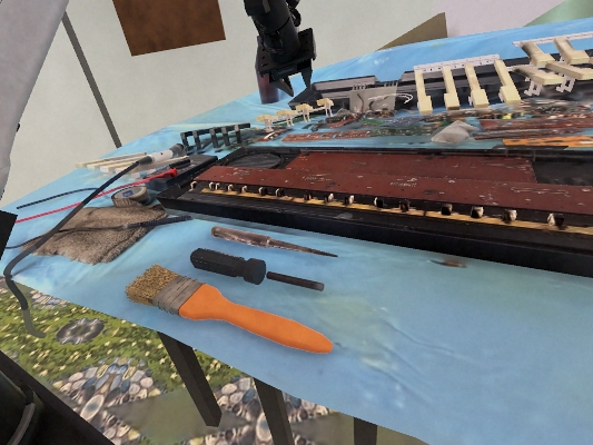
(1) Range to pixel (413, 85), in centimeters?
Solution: 84.5cm
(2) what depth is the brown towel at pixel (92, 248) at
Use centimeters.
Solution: 31.6cm
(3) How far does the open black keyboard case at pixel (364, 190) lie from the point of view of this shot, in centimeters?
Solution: 32.2cm
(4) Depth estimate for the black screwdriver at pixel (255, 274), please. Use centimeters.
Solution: 24.0cm
